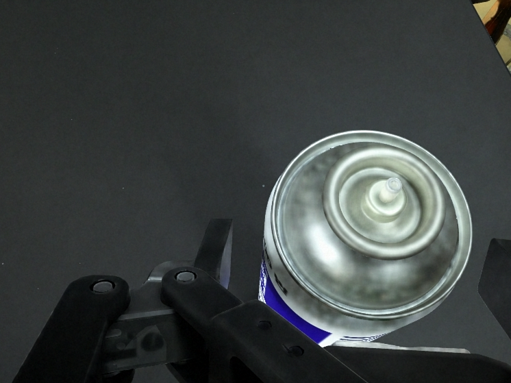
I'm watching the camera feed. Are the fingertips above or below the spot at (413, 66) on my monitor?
Below
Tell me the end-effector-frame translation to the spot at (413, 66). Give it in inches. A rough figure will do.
Right by 3 inches / up by 2 inches / forward by 9 inches
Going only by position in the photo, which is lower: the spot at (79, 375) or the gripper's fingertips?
The spot at (79, 375)
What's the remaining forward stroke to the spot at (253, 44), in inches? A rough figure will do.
9 inches
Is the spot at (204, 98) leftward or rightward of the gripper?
Left
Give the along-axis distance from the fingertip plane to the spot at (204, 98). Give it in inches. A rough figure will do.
8 inches
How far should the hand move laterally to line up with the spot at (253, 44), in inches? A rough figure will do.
Left by 2 inches
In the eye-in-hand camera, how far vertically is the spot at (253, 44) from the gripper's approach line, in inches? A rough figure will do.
Up by 2 inches
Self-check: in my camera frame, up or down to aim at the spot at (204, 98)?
Up
